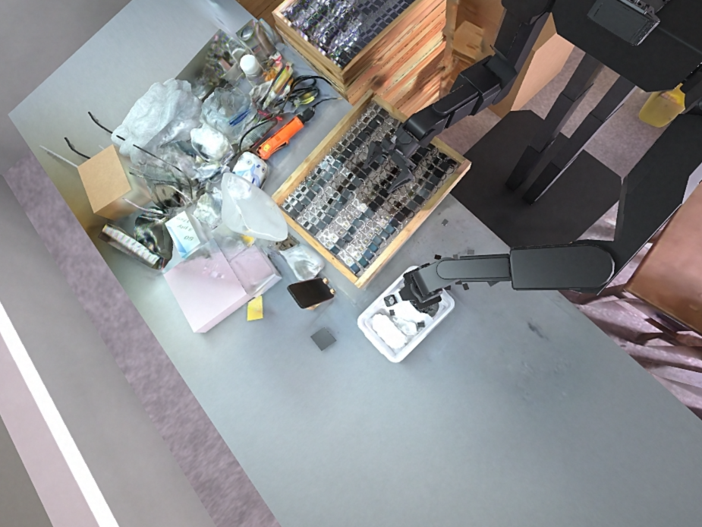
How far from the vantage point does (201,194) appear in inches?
48.18

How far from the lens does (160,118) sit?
119.6 cm

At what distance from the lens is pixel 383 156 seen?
1.080m

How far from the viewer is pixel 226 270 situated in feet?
3.612

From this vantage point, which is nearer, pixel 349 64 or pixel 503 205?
pixel 349 64

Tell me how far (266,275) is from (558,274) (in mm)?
767

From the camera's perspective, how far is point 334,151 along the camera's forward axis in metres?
1.106

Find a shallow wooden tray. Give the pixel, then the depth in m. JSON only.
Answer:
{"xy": [319, 246], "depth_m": 1.039}

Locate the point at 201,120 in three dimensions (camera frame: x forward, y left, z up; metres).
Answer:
(1.188, 0.504, 0.482)

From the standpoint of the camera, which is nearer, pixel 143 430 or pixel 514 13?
pixel 514 13

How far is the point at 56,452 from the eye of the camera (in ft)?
0.820

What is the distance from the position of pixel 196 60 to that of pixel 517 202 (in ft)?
4.562

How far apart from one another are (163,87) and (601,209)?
176.2cm

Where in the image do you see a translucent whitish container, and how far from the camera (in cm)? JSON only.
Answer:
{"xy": [243, 203], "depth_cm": 103.1}

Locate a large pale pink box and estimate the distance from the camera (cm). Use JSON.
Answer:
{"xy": [221, 287], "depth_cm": 109.4}

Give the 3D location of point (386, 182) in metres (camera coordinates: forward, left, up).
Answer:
(1.057, -0.105, 0.241)

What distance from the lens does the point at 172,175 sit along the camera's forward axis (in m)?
1.190

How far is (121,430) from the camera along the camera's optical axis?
175.0 centimetres

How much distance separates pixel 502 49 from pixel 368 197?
49.4cm

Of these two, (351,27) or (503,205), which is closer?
(351,27)
